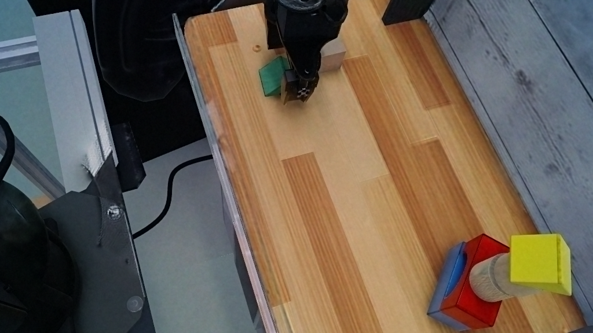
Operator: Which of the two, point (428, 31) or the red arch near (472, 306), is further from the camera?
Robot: point (428, 31)
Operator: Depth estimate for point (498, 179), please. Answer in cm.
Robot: approximately 44.0 centimeters
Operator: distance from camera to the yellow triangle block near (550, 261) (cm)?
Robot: approximately 27.1 centimeters
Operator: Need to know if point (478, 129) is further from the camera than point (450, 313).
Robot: yes
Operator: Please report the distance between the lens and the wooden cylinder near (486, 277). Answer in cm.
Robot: approximately 31.6 centimeters
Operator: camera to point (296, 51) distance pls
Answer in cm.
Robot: approximately 37.8 centimeters
